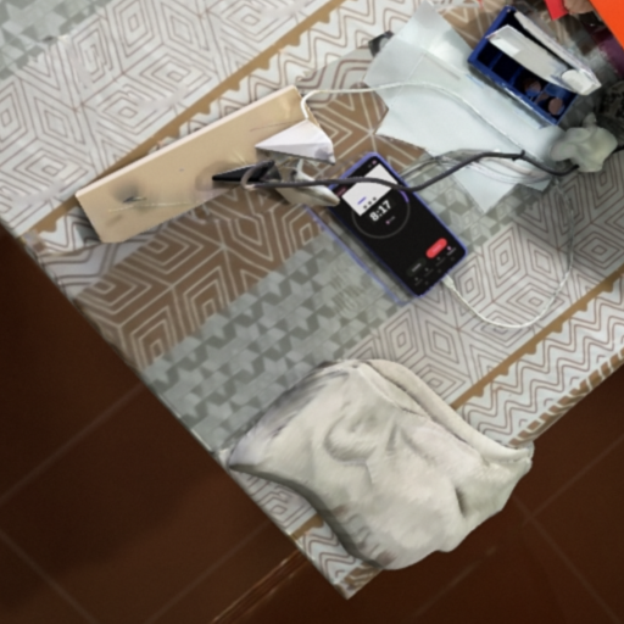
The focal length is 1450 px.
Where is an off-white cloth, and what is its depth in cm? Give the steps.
Pixel: (401, 462)
Edge pixels: (332, 529), (431, 388)
Size in pixels = √((431 − 332)² + (529 − 388)²) = 172 px
Real size ≈ 19.5 cm
Depth = focal length × real size ÷ size in pixels = 1450 × 19.5 ÷ 172 = 164.4 cm
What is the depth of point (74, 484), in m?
2.32
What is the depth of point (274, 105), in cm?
150.3
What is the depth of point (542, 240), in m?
1.67
